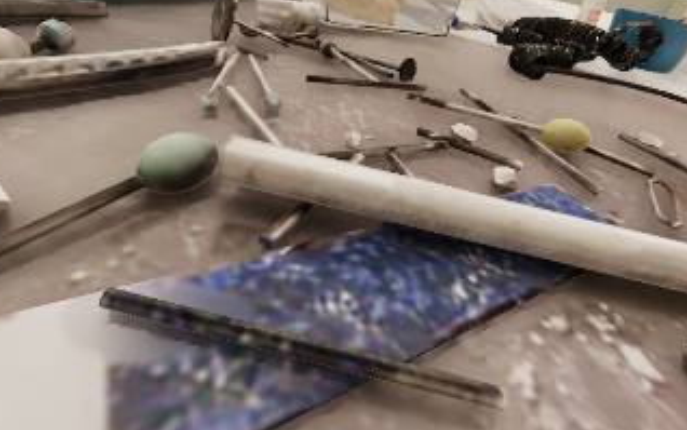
- How far back from the lens is the silvery rod at pixel column 262, row 173?
(a) 5.6 cm (b) 11.9 cm
- (a) 5.6 cm
- What's the z-distance of the surface at column 39, row 422 from the camera?
(a) 3.5 cm (b) 1.9 cm
- (a) 3.5 cm
- How far would I have to move to get from the silvery rod at pixel column 262, row 173 to the surface at column 312, row 46 in a straight line?
(a) 19.7 cm (b) 5.6 cm (c) 10.5 cm (d) 3.0 cm
- (c) 10.5 cm
